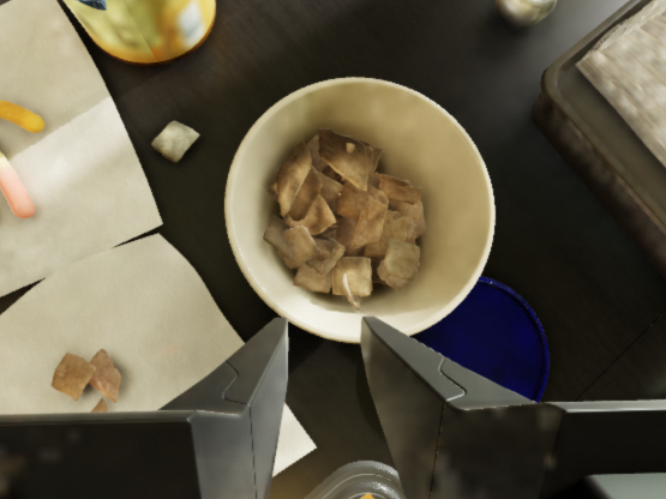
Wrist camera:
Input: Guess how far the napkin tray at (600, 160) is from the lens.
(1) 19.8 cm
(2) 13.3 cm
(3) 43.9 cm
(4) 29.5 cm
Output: 1
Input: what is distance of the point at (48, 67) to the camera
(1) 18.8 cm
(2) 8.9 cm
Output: 1
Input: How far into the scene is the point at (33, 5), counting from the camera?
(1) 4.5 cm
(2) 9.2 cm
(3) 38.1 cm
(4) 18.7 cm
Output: 4
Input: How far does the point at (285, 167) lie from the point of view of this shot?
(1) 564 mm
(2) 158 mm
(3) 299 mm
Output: 2
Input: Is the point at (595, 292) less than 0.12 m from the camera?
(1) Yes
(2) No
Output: 2
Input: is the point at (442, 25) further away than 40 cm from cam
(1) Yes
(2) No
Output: 2
